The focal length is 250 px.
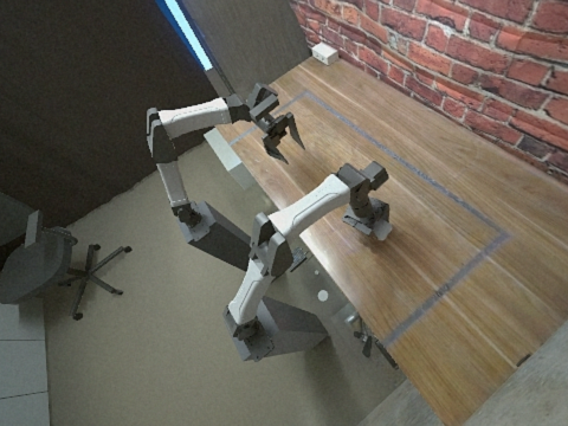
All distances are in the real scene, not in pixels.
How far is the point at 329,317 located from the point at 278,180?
0.987 m

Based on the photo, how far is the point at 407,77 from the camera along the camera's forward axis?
0.943 meters

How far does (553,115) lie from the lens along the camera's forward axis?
1.942ft

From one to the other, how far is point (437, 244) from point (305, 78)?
1.037m

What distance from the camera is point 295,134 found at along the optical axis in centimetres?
79.9

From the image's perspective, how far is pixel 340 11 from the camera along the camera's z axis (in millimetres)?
1053

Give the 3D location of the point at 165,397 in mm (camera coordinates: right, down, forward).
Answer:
(-731, 1167, 1677)

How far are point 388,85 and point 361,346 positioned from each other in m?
1.398

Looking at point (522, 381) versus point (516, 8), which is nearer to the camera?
point (522, 381)

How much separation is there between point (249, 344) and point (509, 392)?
662mm

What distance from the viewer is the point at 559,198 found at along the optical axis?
632mm

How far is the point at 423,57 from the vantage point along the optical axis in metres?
0.808

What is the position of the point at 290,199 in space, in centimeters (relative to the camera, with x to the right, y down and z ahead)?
(3.5, -5.4, 96.3)

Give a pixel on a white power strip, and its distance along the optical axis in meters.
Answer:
(331, 57), 1.225 meters

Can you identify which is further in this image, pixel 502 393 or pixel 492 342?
pixel 492 342

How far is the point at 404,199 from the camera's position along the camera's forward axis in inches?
31.54

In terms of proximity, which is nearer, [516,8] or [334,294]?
[516,8]

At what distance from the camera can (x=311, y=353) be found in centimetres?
147.2
